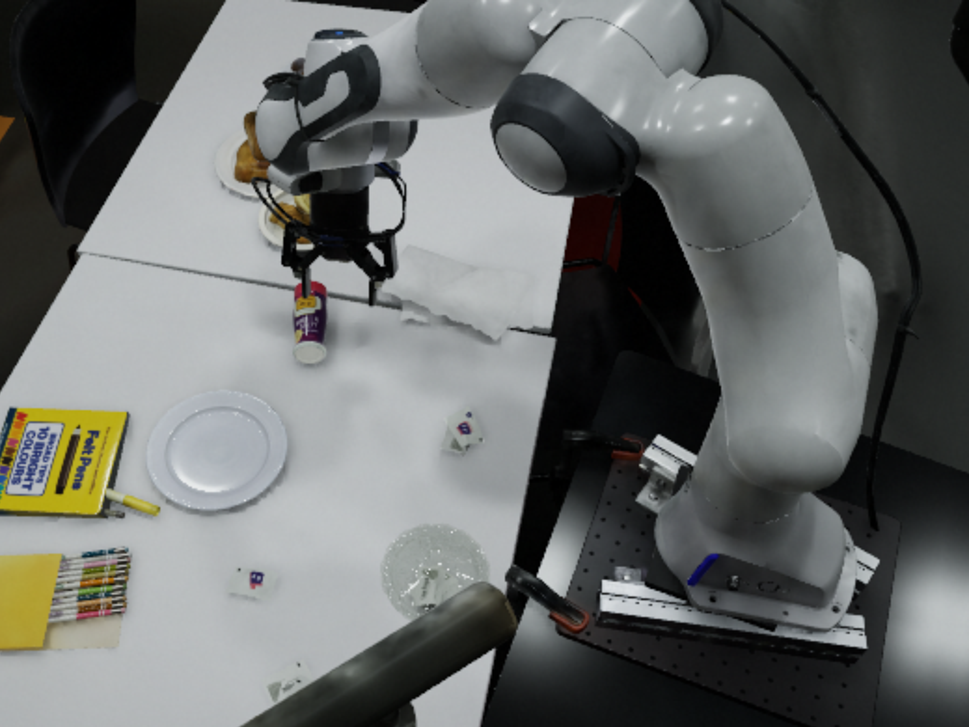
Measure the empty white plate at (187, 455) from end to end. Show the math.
Real size ≈ 19.0 cm
Opposite edges: (145, 450), (286, 450)
Size in pixels = 286 − 145 = 141 px
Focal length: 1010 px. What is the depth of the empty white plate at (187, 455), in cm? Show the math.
Depth = focal length × real size / size in pixels = 1010 × 19.0 / 141 = 136.1 cm
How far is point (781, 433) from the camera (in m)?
0.83
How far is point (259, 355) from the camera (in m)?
1.47
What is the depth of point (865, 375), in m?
0.88
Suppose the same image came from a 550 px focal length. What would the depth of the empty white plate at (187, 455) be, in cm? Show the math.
Depth = focal length × real size / size in pixels = 550 × 19.0 / 141 = 74.1 cm
